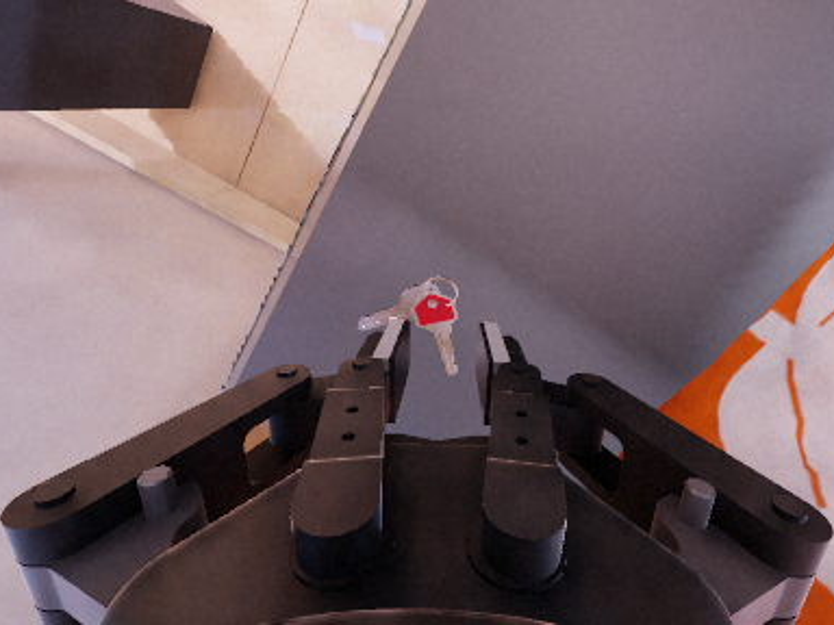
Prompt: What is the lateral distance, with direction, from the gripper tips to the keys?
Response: 0.6 inches to the left

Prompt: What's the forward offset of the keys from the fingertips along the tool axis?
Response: 2.5 inches

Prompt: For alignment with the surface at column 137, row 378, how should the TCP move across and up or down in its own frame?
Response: 11.9 inches to the left, 5.0 inches down

